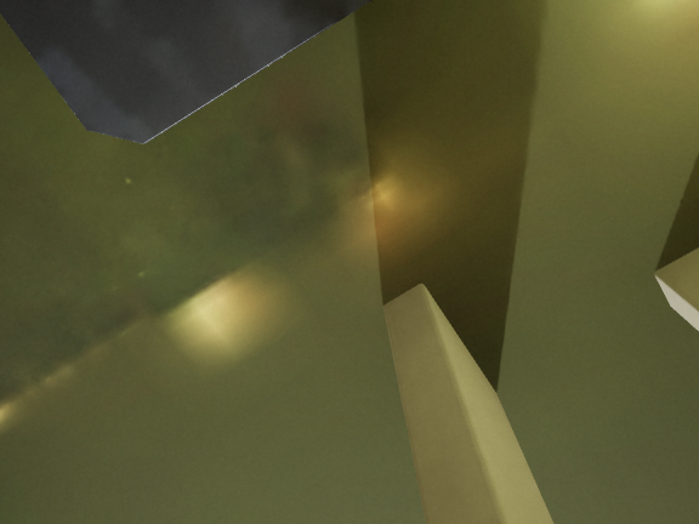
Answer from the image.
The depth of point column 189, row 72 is 986mm.
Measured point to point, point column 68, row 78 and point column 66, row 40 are 53mm apart.
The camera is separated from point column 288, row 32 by 971mm.
